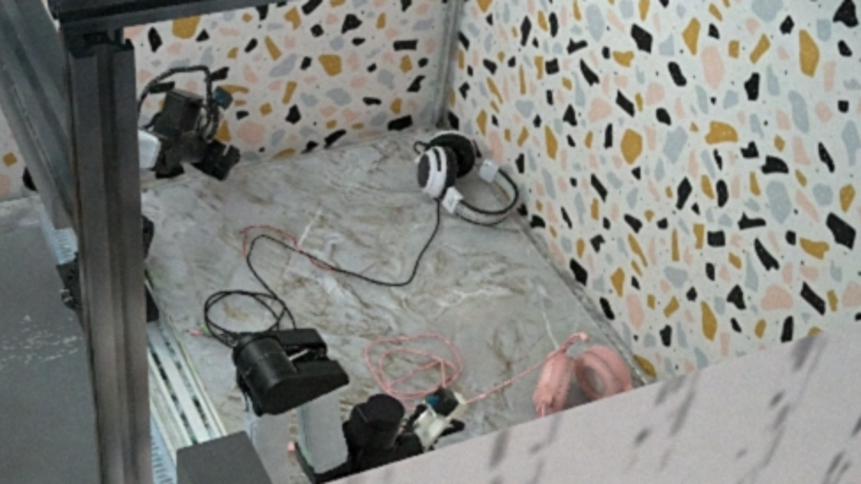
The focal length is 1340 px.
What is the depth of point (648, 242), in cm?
226.1
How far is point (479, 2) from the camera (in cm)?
257.2
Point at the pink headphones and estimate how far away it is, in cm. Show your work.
Position in the image: (604, 371)
Opposite edges: (536, 388), (624, 362)
Span in pixels = √((624 - 536)² + (388 - 362)²) = 92 px
Real span ≈ 15.3 cm
Distance from the camera = focal length · real span / span in pixels = 1340 · 15.3 / 92 = 222.8 cm
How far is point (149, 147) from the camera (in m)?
2.18
